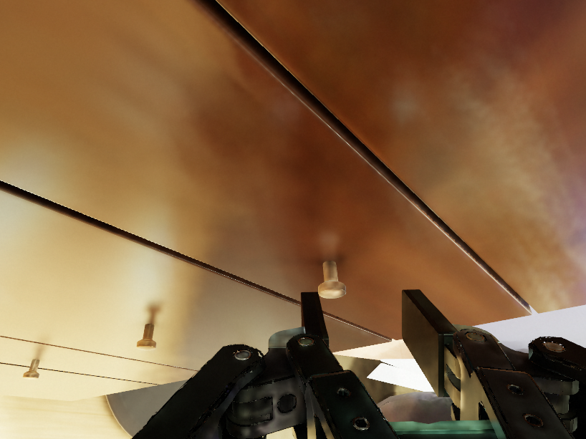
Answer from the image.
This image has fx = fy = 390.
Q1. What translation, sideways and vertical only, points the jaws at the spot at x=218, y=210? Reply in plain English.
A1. About 5.8 cm to the left and 4.2 cm up.

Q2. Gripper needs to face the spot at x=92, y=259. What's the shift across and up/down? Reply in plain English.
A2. Just 12.8 cm to the left and 1.1 cm up.

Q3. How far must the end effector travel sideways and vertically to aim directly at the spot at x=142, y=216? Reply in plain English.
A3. Move 9.1 cm to the left and 3.9 cm up.

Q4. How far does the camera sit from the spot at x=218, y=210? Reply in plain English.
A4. The spot at x=218, y=210 sits about 16.2 cm away.

